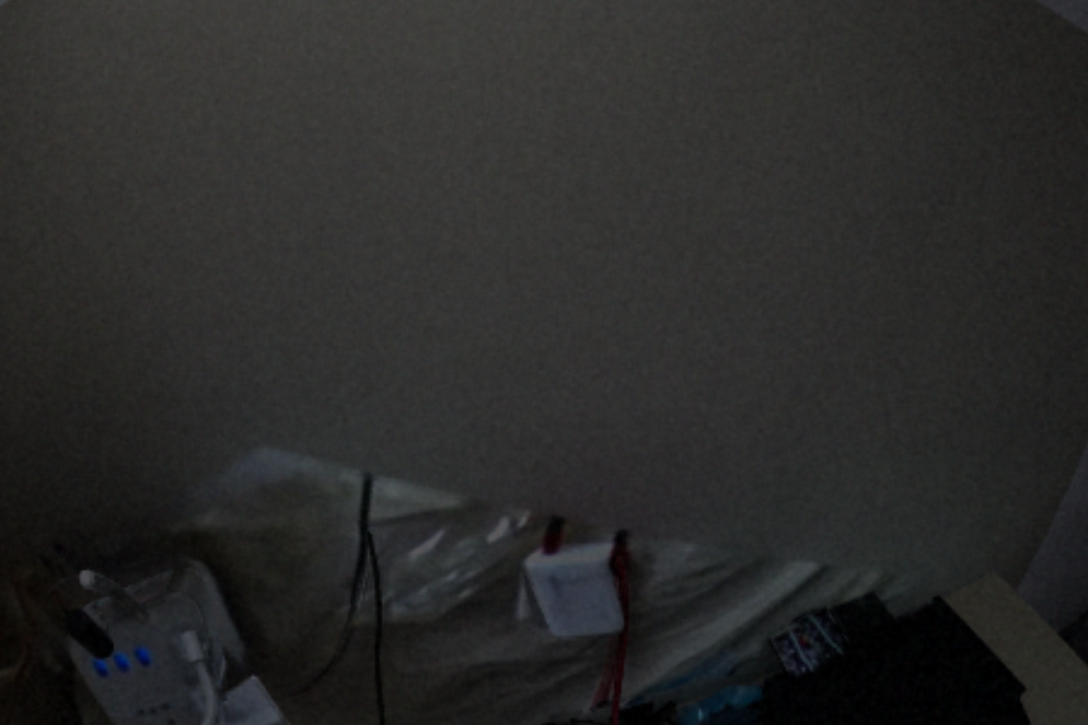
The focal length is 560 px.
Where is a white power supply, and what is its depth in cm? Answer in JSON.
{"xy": [557, 612], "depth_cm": 33.6}
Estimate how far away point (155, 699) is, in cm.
22.0
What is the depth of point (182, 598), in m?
0.23
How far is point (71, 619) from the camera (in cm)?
16.2
